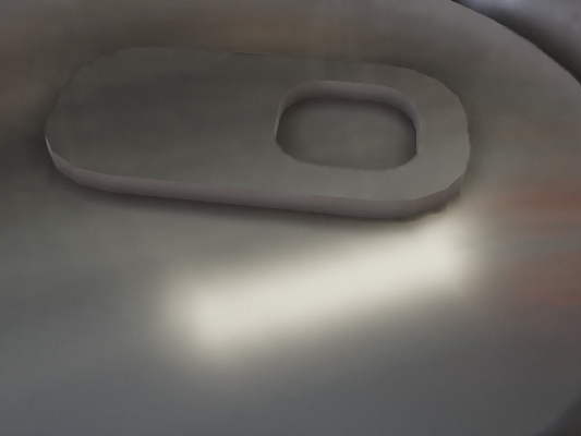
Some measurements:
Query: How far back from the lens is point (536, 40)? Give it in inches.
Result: 2.0 in
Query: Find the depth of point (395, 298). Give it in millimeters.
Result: 32 mm
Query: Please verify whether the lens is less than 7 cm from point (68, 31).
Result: Yep
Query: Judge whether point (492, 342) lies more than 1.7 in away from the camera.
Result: Nope
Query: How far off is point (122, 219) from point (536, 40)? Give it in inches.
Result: 1.3 in
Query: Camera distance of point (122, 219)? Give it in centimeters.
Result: 3.5 cm
